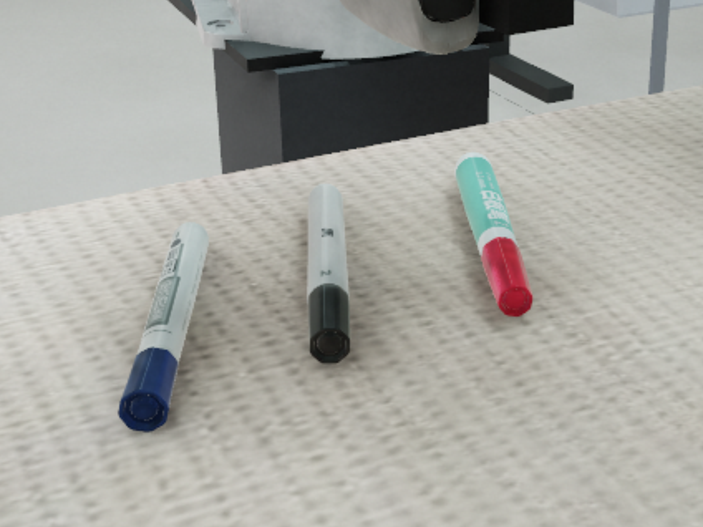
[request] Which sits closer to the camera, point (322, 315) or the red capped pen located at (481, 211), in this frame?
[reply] Point (322, 315)
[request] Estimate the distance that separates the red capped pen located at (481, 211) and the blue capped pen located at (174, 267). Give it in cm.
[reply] Around 13 cm
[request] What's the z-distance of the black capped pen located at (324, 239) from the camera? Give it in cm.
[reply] Around 55 cm
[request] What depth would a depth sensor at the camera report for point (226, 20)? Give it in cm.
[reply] Around 88 cm
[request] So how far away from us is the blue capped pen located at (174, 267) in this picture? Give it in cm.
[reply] Around 53 cm
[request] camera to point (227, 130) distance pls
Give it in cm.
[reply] Around 94 cm
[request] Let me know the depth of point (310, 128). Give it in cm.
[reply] Around 83 cm
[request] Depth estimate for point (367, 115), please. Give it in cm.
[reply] Around 84 cm
